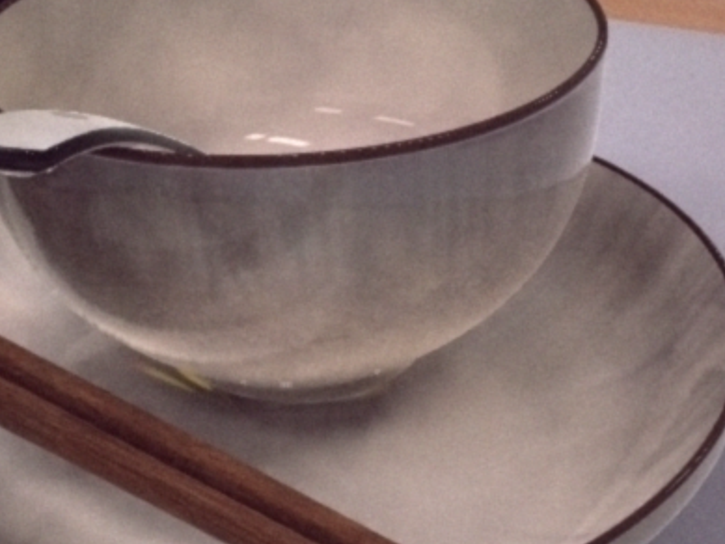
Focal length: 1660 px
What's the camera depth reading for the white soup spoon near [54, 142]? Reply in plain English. Roughly 235 millimetres.
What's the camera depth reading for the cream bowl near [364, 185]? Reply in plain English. Roughly 258 millimetres.
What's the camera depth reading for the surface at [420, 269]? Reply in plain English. Roughly 271 millimetres.
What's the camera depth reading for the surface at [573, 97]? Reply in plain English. Roughly 279 millimetres.
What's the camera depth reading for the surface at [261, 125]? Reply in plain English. Roughly 366 millimetres.
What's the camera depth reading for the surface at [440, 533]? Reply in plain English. Roughly 282 millimetres.
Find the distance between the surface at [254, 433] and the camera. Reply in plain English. Roughly 306 millimetres from the viewpoint.
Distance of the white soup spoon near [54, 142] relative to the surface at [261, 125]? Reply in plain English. Estimated: 134 millimetres.
